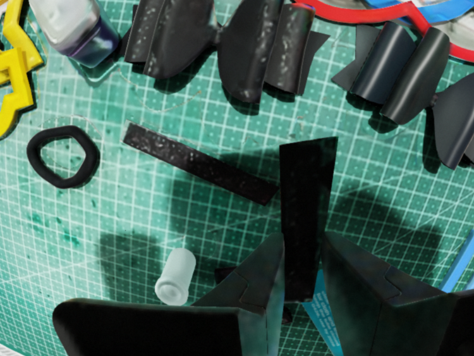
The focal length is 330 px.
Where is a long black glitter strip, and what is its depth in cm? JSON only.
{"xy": [165, 149], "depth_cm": 14.8}
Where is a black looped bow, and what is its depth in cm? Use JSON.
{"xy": [391, 61], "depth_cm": 12.6}
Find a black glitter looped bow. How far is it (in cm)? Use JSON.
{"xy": [256, 57], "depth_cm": 11.9}
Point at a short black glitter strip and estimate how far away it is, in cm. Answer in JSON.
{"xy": [305, 206], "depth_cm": 10.5}
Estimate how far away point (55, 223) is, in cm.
16.3
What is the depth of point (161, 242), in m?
0.17
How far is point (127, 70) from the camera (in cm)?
13.6
